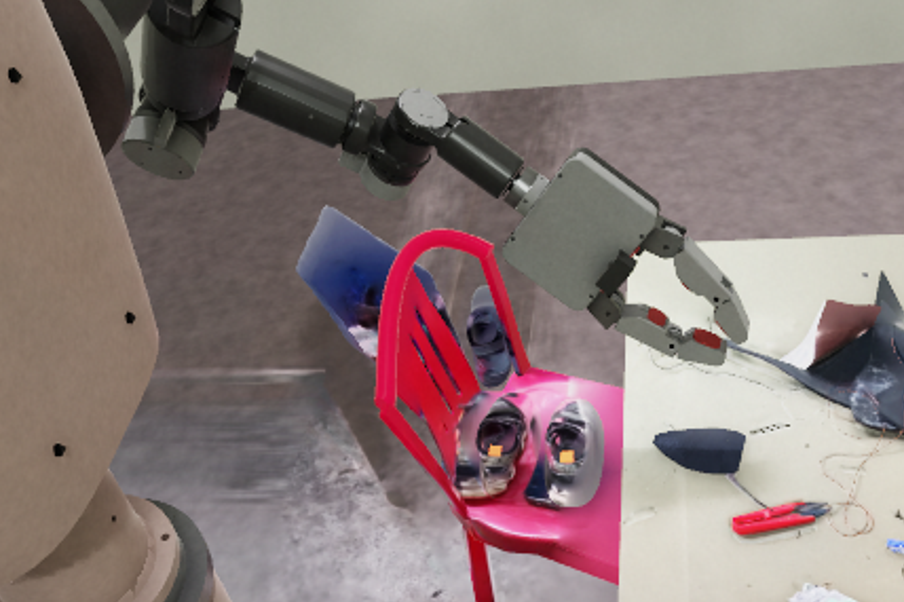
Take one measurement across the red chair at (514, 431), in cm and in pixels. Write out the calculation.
True span ≈ 54.1 cm
Edge pixels: (425, 232), (577, 570)
Apparent span = sqrt((577 - 425)^2 + (570 - 232)^2) = 371 px
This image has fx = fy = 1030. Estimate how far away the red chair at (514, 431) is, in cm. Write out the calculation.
Distance from the camera = focal length * true span / apparent span = 1030 * 54.1 / 371 = 150.2 cm
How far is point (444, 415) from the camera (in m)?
1.507
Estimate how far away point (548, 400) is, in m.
1.621
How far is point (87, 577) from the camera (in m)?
0.656
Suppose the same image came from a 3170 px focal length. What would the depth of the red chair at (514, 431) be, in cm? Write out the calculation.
Distance from the camera = focal length * true span / apparent span = 3170 * 54.1 / 371 = 462.3 cm
